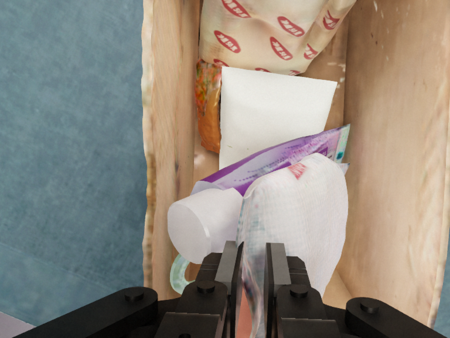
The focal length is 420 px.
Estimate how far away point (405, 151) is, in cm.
22.7
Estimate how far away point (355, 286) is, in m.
0.299
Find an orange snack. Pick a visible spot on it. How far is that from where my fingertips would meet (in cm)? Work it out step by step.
Where the fingertips would meet: pixel (253, 274), depth ≈ 15.2 cm
Orange snack: pixel (204, 87), depth ≈ 29.8 cm
Forward = object depth - fingertip depth = 29.8 - 15.2 = 14.6 cm
Right of the fingertips ≈ -3.7 cm
Down from the fingertips ≈ -9.7 cm
Straight-line distance = √(forward² + right² + down²) = √(14.6² + (-3.7)² + (-9.7)²) = 17.9 cm
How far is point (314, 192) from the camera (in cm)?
19.7
